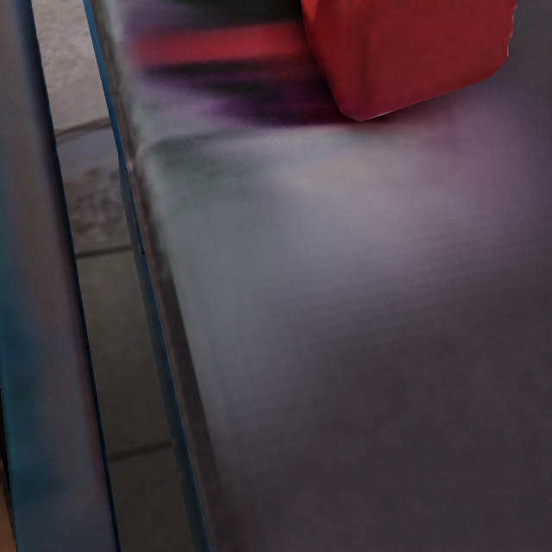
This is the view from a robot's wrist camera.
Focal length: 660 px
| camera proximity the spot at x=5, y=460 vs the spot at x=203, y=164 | the spot at x=203, y=164 |
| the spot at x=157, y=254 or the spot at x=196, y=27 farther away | the spot at x=196, y=27 |
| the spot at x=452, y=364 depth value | 257mm |
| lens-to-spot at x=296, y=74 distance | 307mm |
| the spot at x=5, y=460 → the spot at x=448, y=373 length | 327mm |
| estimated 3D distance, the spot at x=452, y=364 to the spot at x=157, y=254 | 124mm |
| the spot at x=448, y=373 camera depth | 255mm |
